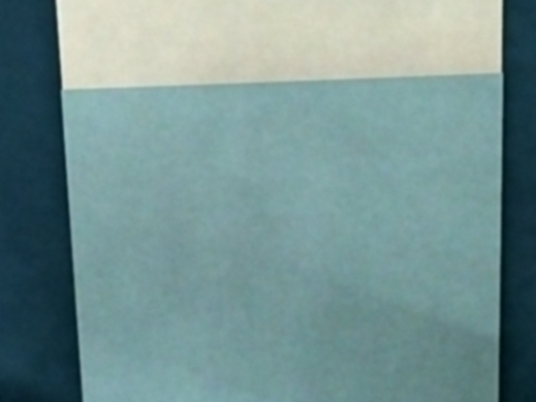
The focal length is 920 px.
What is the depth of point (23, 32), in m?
0.15
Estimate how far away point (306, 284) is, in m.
0.15
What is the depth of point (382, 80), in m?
0.14
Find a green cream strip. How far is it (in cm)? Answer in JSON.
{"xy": [292, 221], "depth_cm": 14.7}
